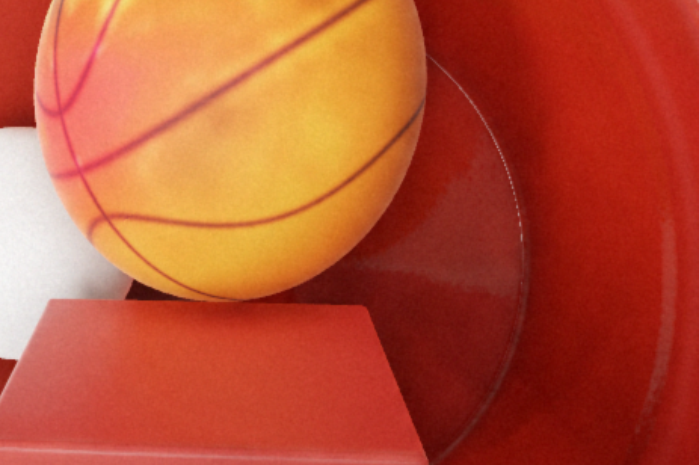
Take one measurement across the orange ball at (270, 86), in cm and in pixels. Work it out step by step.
Real size ≈ 5.3 cm
Opposite edges: (34, 86), (425, 86)
Size in pixels = 425 − 34 = 391 px
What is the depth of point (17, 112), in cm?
19.5
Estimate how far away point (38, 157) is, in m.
0.168
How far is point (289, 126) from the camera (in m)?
0.129
